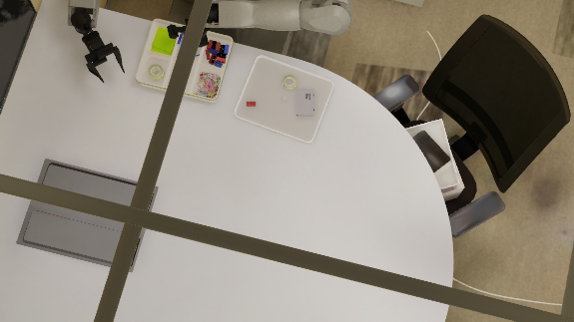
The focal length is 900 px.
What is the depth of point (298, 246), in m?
3.126
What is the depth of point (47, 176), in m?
3.108
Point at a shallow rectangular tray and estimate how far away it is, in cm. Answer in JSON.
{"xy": [271, 103], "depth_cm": 323.8}
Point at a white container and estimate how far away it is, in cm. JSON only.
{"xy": [448, 176], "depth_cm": 341.4}
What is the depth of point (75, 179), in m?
3.113
